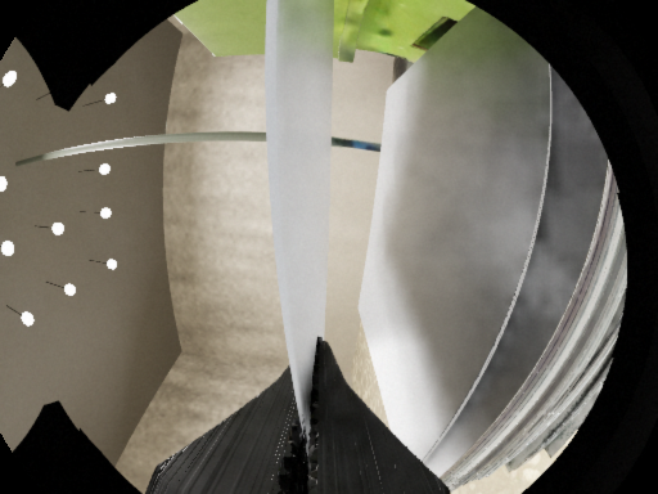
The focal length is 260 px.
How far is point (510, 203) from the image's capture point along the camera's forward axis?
106mm

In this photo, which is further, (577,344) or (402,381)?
(402,381)

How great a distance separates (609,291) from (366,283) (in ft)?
1.164

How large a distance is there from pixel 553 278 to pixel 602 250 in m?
0.027

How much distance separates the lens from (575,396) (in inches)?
4.51

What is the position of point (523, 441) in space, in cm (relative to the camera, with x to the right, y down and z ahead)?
(15.9, 15.9, 12.7)

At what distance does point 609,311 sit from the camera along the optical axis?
0.084 m

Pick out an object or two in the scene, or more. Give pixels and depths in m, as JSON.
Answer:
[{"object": "grey metal sheet", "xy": [274, 109], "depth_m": 0.019}]

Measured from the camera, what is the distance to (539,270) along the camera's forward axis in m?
0.091

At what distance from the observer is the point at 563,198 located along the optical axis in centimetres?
7.7

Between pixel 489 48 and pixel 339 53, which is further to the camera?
pixel 339 53

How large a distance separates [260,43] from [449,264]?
145.6 cm

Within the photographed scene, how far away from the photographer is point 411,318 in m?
0.221

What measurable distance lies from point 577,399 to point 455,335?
0.142 m

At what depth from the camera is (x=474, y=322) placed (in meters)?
0.128

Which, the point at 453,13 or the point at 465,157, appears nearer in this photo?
the point at 465,157

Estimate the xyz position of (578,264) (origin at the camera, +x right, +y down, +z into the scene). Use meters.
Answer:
(0.097, 0.007, 0.068)

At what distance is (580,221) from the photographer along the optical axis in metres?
0.068
